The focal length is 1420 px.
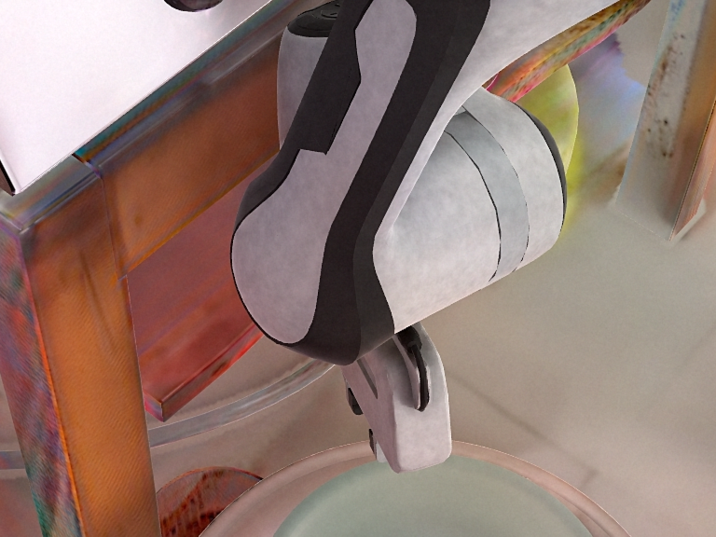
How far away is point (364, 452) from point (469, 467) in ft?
0.439

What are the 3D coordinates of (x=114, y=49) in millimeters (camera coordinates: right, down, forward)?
(-120, -108, 697)

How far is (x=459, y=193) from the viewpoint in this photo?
0.684 m

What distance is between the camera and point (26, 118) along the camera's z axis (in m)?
0.668

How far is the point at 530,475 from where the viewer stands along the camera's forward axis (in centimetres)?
105.3

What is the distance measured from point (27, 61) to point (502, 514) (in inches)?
18.51

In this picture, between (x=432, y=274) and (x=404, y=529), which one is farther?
(x=404, y=529)

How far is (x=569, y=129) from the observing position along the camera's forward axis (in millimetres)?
1501

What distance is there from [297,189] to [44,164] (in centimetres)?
13.1

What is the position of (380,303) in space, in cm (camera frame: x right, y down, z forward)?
(1.1, 1.6, 66.3)

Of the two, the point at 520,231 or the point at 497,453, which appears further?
the point at 497,453

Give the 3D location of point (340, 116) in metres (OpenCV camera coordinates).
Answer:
(-0.007, -0.065, 0.603)

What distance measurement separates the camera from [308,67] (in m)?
0.740

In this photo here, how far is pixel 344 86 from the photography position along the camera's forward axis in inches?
23.46

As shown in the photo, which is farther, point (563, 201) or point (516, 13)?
point (563, 201)

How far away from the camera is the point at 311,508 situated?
921mm

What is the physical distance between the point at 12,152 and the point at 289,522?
348 millimetres

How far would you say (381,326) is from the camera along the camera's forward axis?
0.672m

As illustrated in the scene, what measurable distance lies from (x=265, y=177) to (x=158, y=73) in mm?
96

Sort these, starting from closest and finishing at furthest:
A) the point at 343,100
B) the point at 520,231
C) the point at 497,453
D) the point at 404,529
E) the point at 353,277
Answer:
the point at 343,100, the point at 353,277, the point at 520,231, the point at 404,529, the point at 497,453

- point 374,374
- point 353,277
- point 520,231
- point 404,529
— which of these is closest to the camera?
point 353,277

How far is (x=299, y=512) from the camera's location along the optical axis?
916mm

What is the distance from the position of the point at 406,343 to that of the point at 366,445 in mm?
300
